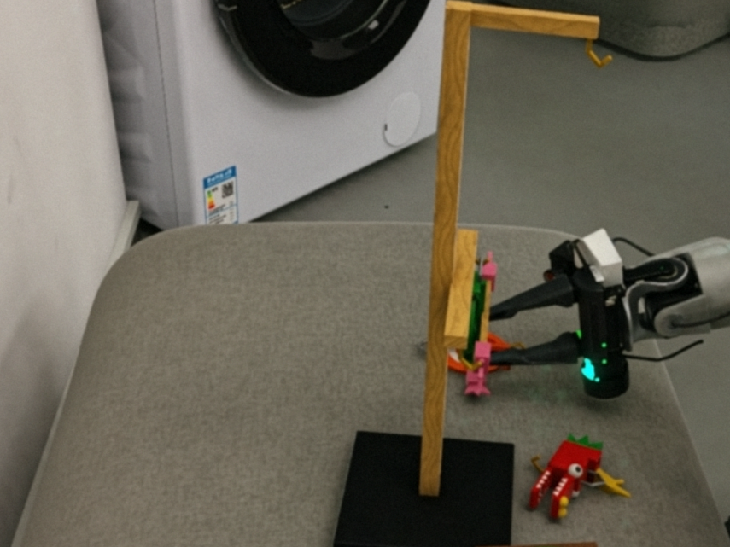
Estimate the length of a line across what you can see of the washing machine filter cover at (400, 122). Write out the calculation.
Real size: about 10.0 cm
Edges: (389, 145), (414, 94)
Size in pixels = sqrt((414 - 389)^2 + (145 - 94)^2) = 57 px
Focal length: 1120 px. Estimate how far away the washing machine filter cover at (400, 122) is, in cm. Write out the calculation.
Depth = focal length * real size / size in pixels = 1120 * 10.0 / 57 = 196.5 cm
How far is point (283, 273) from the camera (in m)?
1.105
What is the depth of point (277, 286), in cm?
108.4
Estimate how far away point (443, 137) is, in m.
0.657
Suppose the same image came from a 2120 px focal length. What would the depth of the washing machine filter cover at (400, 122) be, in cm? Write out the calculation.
Depth = focal length * real size / size in pixels = 2120 * 10.0 / 57 = 371.9 cm
